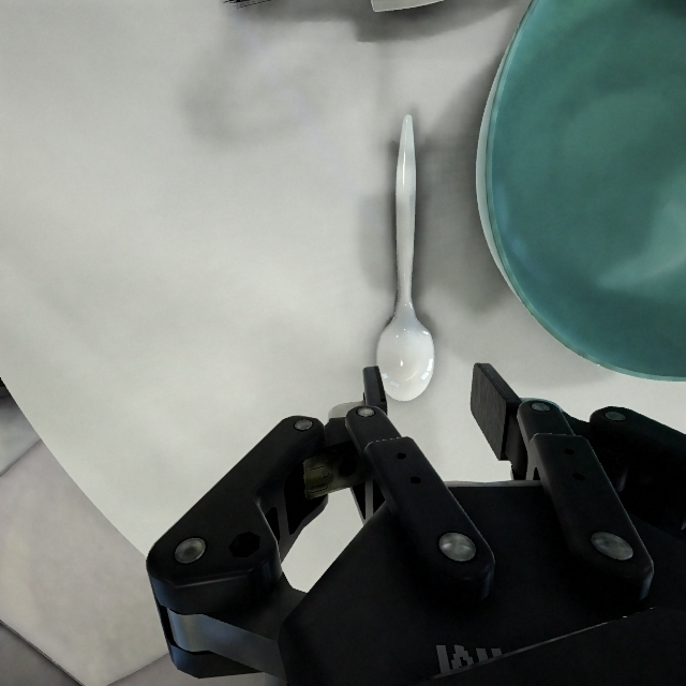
Prompt: Is point [579, 535] further back in the scene than the white plastic spoon at [407, 374]?
A) Yes
B) No
Response: B)

Prompt: Of point [54, 581] and point [204, 128], which one is farther from the camera?
A) point [204, 128]
B) point [54, 581]
Response: B)

Prompt: Please tell me the depth of point [612, 1] as seen from the camera.
A) 0.630 m
B) 0.173 m
C) 0.330 m
Response: B)

Prompt: What is the true 3D distance from the white plastic spoon at [407, 374] to point [612, 1]?
A) 0.182 m
B) 0.088 m
C) 0.043 m
D) 0.374 m
Response: A)

Prompt: How far is it from point [54, 581] over to point [204, 128]?
A) 0.765 m
B) 0.465 m
Response: A)

Prompt: How far does the camera sit from point [284, 258]?
A) 0.033 m
B) 0.219 m
C) 0.062 m
D) 0.116 m
Response: B)

Prompt: Need the farther of point [487, 392] and point [205, 313] from the camera.
A) point [487, 392]
B) point [205, 313]
Response: B)

Prompt: Point [487, 392] from point [284, 258], distance?
A) 0.208 m
B) 0.124 m
C) 0.587 m
D) 0.349 m
Response: B)

